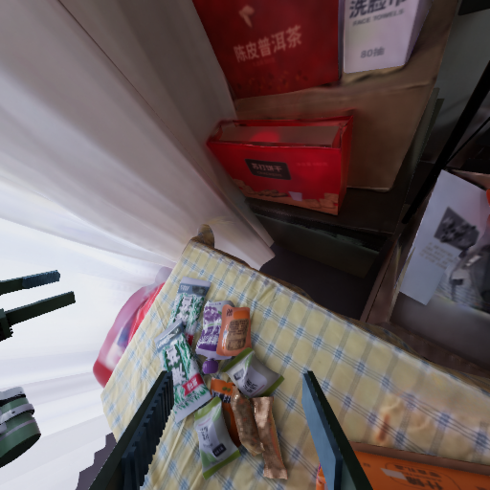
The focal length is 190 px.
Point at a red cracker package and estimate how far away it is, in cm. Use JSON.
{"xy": [326, 186], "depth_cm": 44.3}
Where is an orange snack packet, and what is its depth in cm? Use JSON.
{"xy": [236, 341], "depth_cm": 32.3}
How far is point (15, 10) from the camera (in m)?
0.209
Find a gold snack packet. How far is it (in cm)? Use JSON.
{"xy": [248, 437], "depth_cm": 26.5}
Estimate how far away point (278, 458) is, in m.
0.253
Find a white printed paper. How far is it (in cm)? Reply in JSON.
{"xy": [436, 233], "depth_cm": 39.5}
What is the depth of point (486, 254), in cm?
38.0
